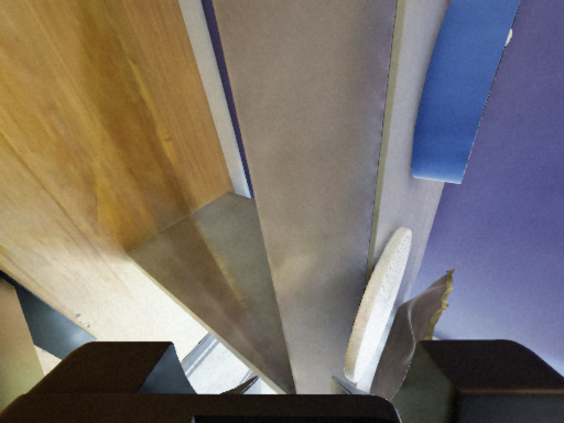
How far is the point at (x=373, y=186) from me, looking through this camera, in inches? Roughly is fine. Roughly 4 inches
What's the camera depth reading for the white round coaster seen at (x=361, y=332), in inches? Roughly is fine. Roughly 5 inches
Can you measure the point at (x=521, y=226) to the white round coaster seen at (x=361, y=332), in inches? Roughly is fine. Roughly 23 inches
